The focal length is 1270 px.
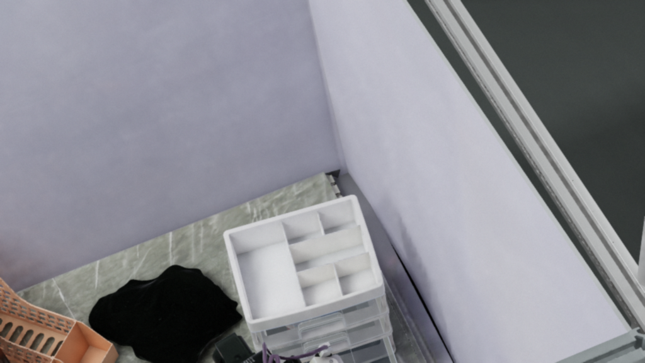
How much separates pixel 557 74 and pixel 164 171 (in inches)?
62.44

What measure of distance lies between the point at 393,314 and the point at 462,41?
2.926 feet

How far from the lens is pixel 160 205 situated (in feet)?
7.924

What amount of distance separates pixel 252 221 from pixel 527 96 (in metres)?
1.330

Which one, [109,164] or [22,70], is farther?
[109,164]

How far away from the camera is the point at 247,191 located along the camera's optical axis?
2479 millimetres

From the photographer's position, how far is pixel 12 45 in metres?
2.013

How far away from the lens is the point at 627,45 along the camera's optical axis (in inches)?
142.33

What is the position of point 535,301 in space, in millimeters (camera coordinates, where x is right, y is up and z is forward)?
(257, -145, 1536)

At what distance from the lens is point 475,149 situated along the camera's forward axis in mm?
1520

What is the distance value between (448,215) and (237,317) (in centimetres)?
66.2

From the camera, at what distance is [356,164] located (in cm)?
243.5

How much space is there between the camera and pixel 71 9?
200.2cm

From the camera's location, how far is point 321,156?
2.485 meters

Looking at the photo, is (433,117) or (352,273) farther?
(352,273)

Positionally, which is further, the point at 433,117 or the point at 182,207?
the point at 182,207

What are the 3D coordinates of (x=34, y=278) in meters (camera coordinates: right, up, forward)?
(-0.553, -0.186, 2.439)

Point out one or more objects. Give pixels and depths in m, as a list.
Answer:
- orange file organizer (82, 340): 2.313 m
- black cloth (157, 326): 2.325 m
